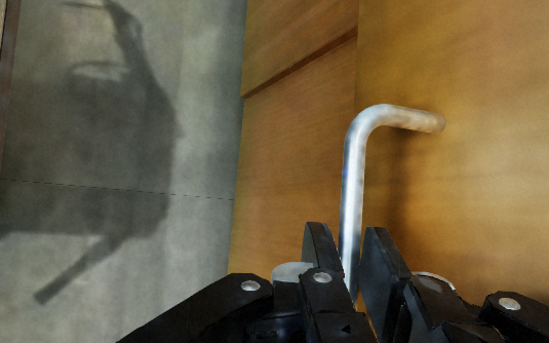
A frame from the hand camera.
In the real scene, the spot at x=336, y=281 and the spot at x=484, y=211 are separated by 0.064 m, point to point.
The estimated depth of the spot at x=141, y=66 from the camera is 0.889 m.
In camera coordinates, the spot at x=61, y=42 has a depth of 0.839 m.
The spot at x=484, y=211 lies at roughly 0.159 m from the camera.
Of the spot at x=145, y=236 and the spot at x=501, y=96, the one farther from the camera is the spot at x=145, y=236.
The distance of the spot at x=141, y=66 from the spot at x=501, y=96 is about 0.811 m.
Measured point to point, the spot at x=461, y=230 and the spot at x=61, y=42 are 0.827 m apart.
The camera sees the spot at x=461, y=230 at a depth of 0.167 m.
